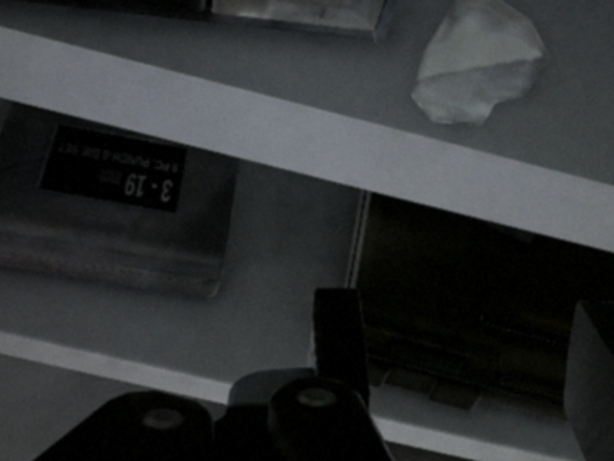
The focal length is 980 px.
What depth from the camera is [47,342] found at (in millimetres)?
578

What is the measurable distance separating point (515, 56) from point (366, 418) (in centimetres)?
33.0

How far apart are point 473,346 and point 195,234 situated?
0.594 ft

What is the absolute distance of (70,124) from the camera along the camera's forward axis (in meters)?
0.640

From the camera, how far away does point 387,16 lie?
15.83 inches

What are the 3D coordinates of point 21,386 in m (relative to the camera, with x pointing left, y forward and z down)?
(0.221, 0.773, 0.121)

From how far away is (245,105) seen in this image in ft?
1.264

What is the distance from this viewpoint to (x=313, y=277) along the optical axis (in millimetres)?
646

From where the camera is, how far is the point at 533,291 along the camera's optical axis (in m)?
0.593

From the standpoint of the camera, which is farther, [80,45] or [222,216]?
[222,216]

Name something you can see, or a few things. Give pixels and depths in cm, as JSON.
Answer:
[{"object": "small crumpled bag", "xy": [490, 53], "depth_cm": 41.9}]

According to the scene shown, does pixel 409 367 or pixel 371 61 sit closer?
pixel 371 61

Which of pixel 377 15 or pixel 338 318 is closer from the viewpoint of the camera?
pixel 338 318

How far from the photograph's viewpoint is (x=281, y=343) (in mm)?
609

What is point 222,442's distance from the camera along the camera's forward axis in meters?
0.122

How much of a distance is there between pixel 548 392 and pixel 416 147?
0.252m

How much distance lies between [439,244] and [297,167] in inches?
8.46

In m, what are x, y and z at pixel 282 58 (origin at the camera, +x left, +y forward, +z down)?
(0.010, 0.395, -0.069)
